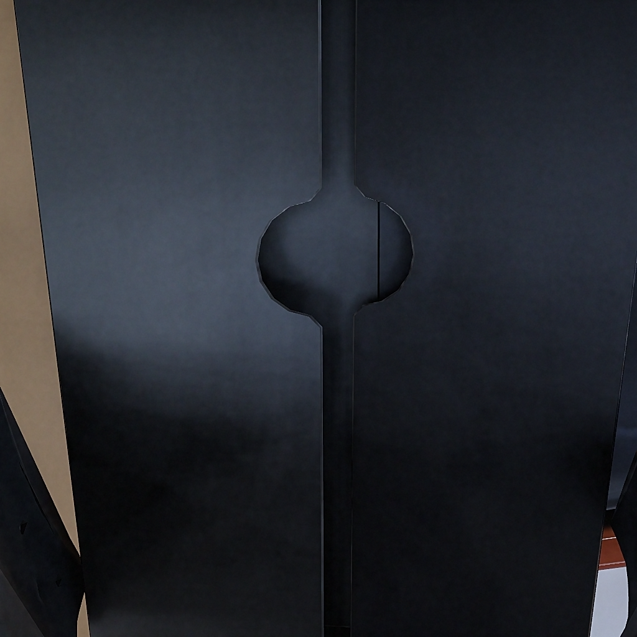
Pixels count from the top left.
> Report the depth value at the spot at pixel (509,440). Answer in m. Number only.
0.112
> Find the real distance, not the image one, between the spot at pixel (149,537) and the spot at pixel (603,535). Answer in m. Number only.
0.260
> Distance of the spot at pixel (149,537) from the lens (m)? Number only.
0.118
> In three-dimensional space, how far apart are the spot at pixel (130,64) and the spot at pixel (381,185) (m)? Number only.
0.044
> How far into the scene is the spot at pixel (603,535), counting from the camera (m)? Number only.
0.305
> Is the spot at pixel (519,391) at less than 0.07 m from the camera?
No
